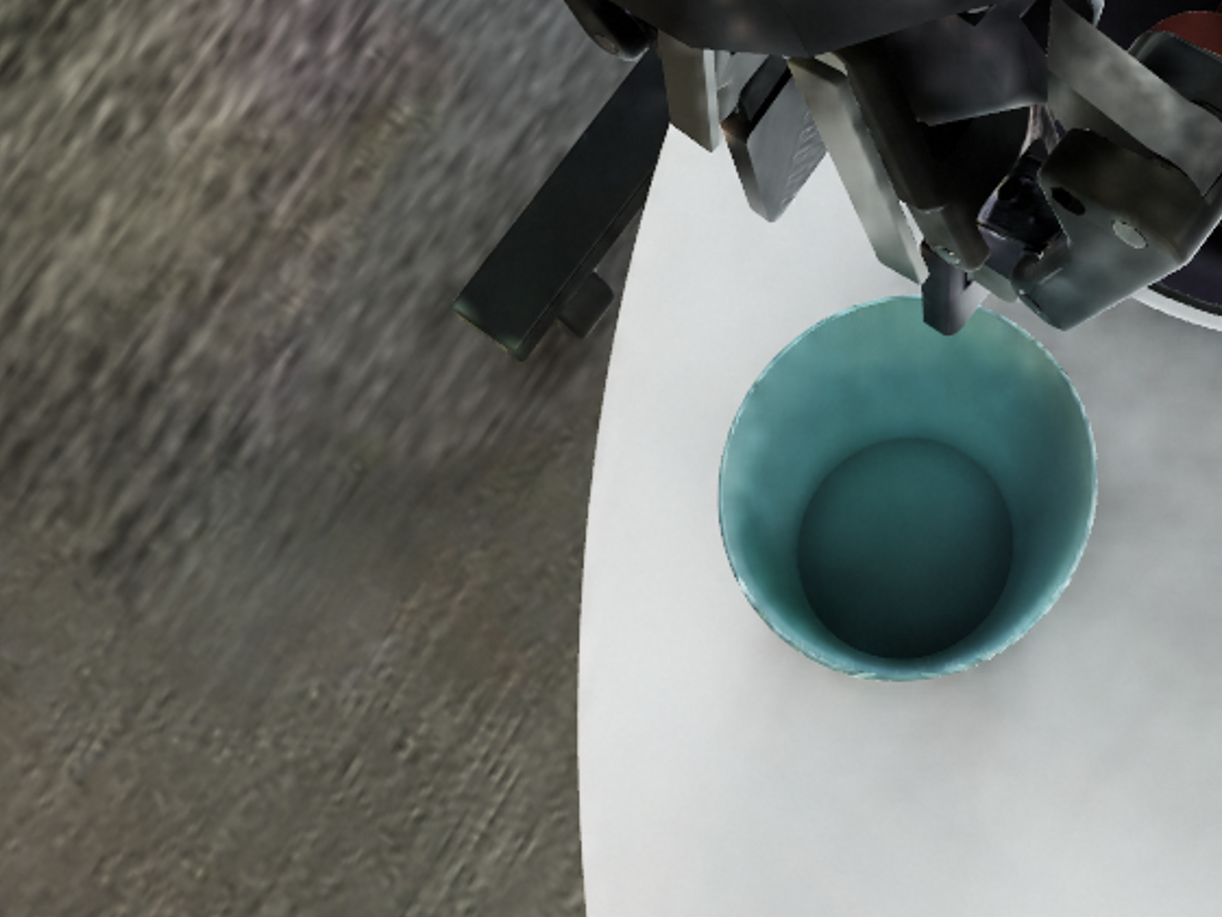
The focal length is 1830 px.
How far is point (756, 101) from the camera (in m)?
0.328
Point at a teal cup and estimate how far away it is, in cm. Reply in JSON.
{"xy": [929, 443], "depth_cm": 45.7}
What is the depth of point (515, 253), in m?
1.163
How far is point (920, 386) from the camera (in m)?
0.429
